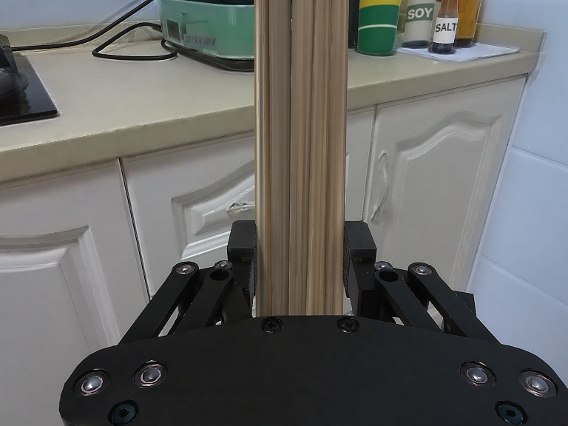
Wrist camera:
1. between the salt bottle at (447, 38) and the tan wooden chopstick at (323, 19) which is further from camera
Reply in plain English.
The salt bottle, it's more distant.
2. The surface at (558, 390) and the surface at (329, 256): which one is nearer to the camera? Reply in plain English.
The surface at (558, 390) is closer to the camera.
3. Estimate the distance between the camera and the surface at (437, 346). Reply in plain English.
Roughly 8.4 cm.
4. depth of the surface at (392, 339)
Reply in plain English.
Roughly 8.6 cm.
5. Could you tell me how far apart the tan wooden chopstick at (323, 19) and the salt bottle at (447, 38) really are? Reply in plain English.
Roughly 83.8 cm in a straight line.
